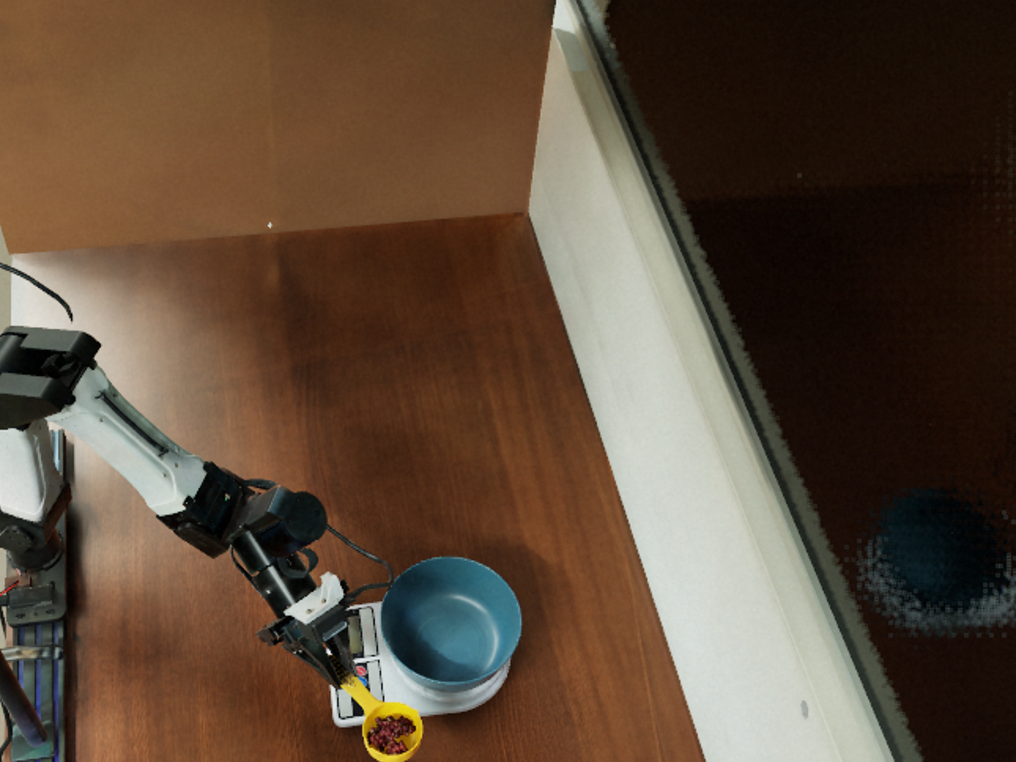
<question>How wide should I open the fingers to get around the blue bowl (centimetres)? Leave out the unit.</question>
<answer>17</answer>
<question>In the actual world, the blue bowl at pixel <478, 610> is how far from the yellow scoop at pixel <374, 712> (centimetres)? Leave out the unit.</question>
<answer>24</answer>
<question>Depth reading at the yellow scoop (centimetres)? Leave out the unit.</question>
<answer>142</answer>
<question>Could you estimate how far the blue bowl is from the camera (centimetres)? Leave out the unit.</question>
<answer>161</answer>
